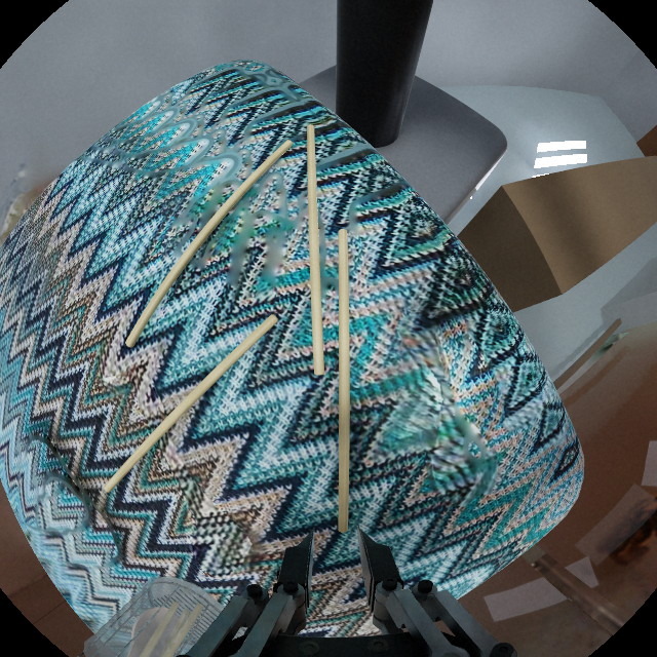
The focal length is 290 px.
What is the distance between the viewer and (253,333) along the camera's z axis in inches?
6.75

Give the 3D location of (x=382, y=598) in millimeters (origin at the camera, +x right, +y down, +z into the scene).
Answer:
(20, 98, 71)

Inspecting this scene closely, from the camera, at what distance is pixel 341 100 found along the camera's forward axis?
38.1 cm

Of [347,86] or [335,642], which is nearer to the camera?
[335,642]

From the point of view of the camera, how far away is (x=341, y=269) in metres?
0.177

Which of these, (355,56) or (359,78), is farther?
(359,78)

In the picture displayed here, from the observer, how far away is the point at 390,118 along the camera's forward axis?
394mm

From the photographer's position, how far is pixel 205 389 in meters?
0.167

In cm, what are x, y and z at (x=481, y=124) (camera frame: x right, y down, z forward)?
(35.6, -47.2, 48.5)

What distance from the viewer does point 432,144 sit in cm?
47.1

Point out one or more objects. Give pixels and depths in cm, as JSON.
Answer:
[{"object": "chopstick", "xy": [343, 353], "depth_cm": 16.9}]

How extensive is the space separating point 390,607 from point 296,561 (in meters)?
0.047

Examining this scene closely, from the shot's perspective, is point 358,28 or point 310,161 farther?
point 358,28

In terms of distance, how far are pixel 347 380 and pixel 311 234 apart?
3.73 inches

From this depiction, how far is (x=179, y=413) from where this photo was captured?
163 mm

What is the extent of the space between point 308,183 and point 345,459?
18.5 cm

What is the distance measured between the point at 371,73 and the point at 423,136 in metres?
0.221

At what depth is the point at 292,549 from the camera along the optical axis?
10.4 centimetres
